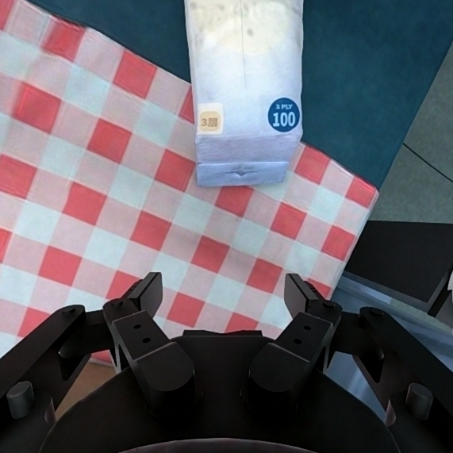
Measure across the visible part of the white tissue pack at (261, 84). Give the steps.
Physical size ~ 9.4 cm
Edges: (192, 84), (302, 84)
Size in pixels = 302 - 192 = 110 px
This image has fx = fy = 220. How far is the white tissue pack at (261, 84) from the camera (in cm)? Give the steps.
Distance from the camera = focal length * physical size / size in pixels = 220 * 9.4 / 110 = 18.8 cm
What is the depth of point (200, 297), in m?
0.290
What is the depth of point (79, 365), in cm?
9.2
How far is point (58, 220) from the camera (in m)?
0.258
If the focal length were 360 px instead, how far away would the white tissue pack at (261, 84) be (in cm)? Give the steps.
Distance from the camera = focal length * physical size / size in pixels = 360 * 9.4 / 110 = 30.8 cm
